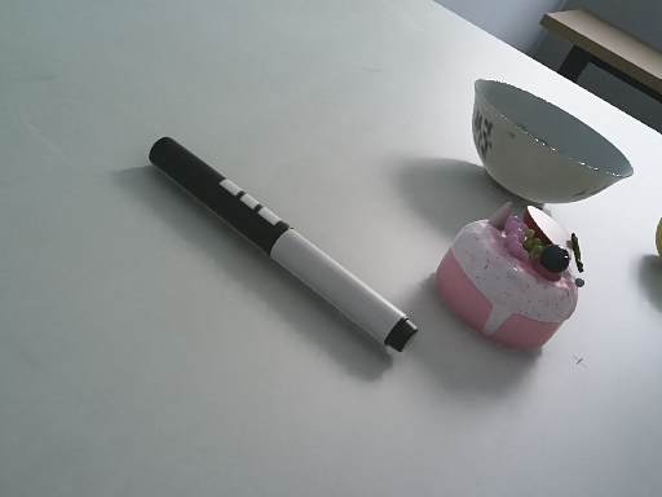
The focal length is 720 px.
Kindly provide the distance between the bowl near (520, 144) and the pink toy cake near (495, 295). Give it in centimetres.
17.0 cm
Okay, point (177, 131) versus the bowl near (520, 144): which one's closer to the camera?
point (177, 131)
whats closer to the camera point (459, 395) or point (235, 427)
point (235, 427)
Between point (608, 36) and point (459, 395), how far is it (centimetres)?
191.0 cm
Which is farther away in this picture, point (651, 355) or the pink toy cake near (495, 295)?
point (651, 355)
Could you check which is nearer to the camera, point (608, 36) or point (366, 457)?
point (366, 457)
